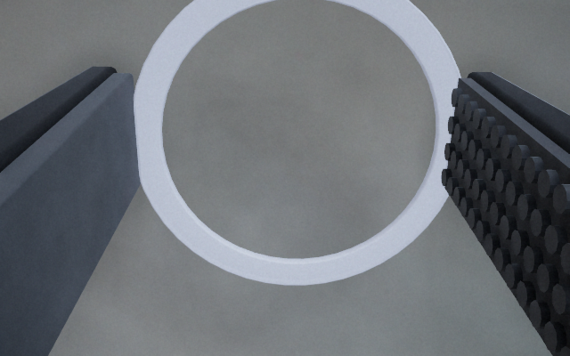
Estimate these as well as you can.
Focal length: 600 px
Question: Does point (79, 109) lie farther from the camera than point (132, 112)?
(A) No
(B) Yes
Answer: (A) No

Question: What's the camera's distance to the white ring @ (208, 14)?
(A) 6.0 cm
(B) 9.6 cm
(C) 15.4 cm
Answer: (B) 9.6 cm

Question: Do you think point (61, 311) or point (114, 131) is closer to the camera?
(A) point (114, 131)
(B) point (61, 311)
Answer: (B) point (61, 311)

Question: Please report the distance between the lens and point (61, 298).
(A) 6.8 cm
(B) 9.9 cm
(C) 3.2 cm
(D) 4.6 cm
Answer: (A) 6.8 cm

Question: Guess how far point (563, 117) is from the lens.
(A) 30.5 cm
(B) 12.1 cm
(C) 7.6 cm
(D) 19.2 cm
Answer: (C) 7.6 cm

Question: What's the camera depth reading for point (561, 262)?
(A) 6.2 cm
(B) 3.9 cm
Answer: (A) 6.2 cm

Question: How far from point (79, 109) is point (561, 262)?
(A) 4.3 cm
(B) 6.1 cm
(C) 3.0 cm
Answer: (B) 6.1 cm

